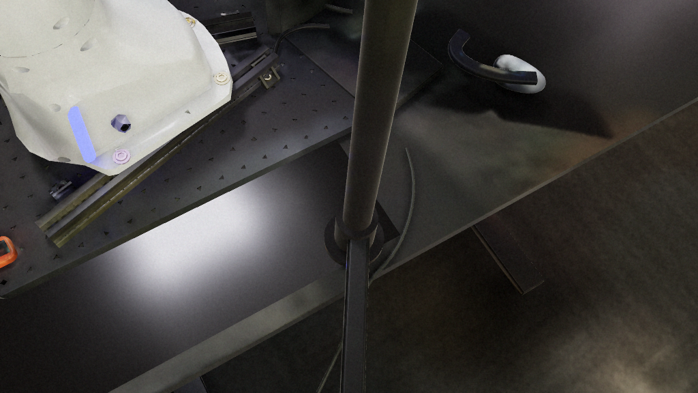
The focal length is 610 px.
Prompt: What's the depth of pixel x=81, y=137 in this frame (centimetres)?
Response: 55.8

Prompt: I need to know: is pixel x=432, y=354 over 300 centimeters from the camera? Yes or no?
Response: no

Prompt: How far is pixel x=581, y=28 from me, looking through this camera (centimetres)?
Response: 78.1

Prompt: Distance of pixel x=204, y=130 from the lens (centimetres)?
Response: 66.9

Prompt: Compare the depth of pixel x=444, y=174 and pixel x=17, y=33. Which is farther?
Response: pixel x=444, y=174

